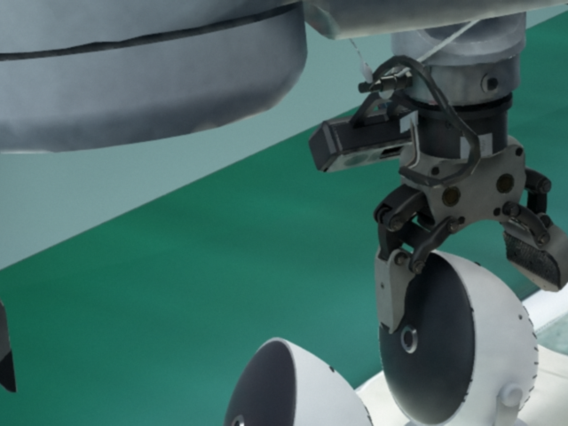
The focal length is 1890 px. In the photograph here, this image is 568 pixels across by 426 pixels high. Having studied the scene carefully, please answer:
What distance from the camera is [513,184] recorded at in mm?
1174

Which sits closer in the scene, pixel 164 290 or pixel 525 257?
pixel 525 257

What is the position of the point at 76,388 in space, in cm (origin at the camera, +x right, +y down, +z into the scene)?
(-15.1, 12.8, 137.8)

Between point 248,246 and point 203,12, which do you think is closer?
point 203,12

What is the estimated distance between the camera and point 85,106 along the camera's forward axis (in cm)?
44.5

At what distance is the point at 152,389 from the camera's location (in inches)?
53.85

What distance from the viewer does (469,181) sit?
45.60 inches

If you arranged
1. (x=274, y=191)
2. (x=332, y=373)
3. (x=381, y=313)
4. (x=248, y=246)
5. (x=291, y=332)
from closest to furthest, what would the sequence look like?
1. (x=332, y=373)
2. (x=381, y=313)
3. (x=291, y=332)
4. (x=248, y=246)
5. (x=274, y=191)

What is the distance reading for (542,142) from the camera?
5.862ft

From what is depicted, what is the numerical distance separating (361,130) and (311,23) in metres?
0.72

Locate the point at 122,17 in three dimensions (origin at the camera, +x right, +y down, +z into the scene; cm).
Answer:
(-3.8, -4.6, 44.1)

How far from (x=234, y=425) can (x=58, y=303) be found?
1.508 ft

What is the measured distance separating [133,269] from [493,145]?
50.6 cm

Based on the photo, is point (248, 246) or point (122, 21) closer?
point (122, 21)

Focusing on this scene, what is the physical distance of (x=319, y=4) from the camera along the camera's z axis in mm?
472

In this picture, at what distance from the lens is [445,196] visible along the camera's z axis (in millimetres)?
1153

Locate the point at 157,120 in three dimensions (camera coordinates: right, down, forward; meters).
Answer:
(-0.030, -0.022, 0.450)

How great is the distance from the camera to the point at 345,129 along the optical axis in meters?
1.23

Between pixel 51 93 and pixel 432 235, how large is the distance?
725mm

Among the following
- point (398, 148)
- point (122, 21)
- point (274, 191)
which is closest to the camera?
point (122, 21)

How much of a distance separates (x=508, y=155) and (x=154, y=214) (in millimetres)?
583

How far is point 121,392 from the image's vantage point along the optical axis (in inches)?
53.79
